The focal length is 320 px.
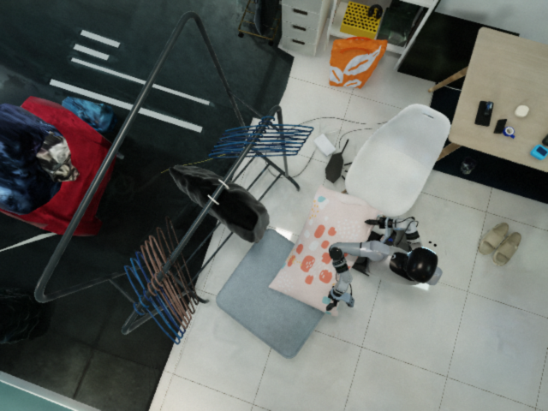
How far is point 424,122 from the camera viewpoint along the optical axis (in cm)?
177.6

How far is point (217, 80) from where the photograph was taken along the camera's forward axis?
2627mm

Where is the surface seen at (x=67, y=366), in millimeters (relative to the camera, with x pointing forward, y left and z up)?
(2319, 1477, -1153)

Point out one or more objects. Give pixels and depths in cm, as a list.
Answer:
- desk (503,57): 179.1 cm
- white chair (401,150): 202.7 cm
- orange shopping bag (355,68): 241.9 cm
- black garment (230,209): 135.2 cm
- clothes rack (48,274): 99.6 cm
- black phone (479,121): 173.0 cm

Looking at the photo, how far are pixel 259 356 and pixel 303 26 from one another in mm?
2377

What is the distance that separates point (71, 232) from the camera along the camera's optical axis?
1.01 metres

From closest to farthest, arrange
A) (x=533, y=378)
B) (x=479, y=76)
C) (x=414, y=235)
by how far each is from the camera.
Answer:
(x=414, y=235)
(x=479, y=76)
(x=533, y=378)

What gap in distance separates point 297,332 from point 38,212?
1.76 meters

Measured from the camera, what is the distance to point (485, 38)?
1813 mm

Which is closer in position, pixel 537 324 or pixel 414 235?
pixel 414 235

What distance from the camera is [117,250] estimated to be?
95.98 inches

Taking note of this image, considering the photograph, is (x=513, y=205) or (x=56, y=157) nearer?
(x=56, y=157)

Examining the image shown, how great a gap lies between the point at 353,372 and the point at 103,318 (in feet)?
6.01

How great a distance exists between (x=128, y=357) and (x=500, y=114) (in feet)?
9.20

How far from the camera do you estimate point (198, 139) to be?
2.55 metres

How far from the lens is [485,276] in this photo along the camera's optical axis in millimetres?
2332

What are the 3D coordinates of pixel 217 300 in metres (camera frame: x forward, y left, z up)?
(2.002, 0.351, -0.589)

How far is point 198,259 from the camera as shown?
2.41 metres
